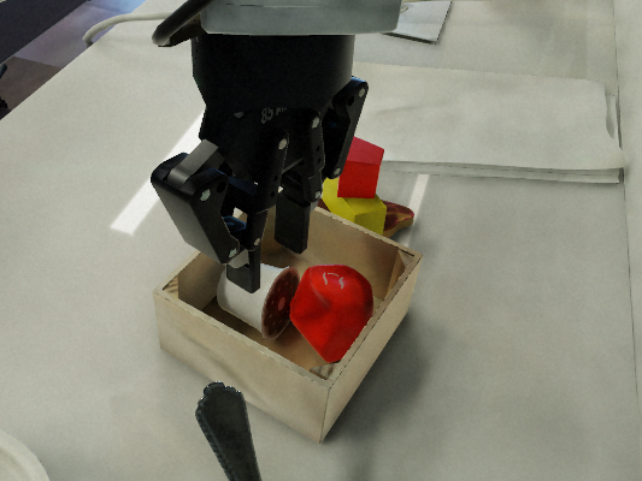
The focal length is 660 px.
Input: Can you see whether the silver spoon located at x=227, y=444 or the white folded paper located at x=496, y=137 is farther from the camera? Answer in a sentence.
Output: The white folded paper sits farther back.
Input: I'd like to know the distance between the spot at pixel x=218, y=17 and the silver spoon located at x=227, y=444. Tell me briefly.
Output: Looks like 20.9 centimeters.
Input: I want to know how far the white power cable located at x=149, y=17 is from the camera. Tell me briefly.
Output: Looks like 72.1 centimeters.
Input: What's the distance from my viewpoint to the spot at pixel x=282, y=236? Tell me briefly.
Output: Somewhere near 39.6 centimeters.
Input: Guess how far the spot at pixel x=473, y=112 is from the lens. Tell me briefly.
Output: About 68.4 centimeters.
